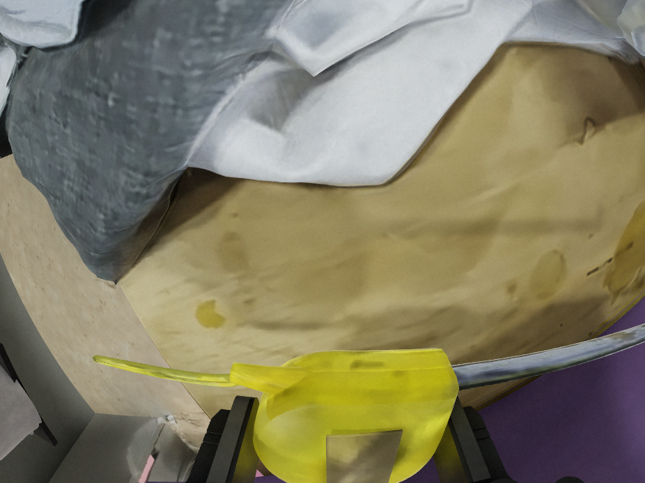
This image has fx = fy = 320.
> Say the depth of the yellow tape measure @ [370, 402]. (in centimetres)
7.4cm
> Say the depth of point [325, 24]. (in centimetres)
8.9cm
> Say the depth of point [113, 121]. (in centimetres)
8.6cm
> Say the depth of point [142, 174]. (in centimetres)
9.6cm
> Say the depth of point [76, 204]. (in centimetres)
11.1cm
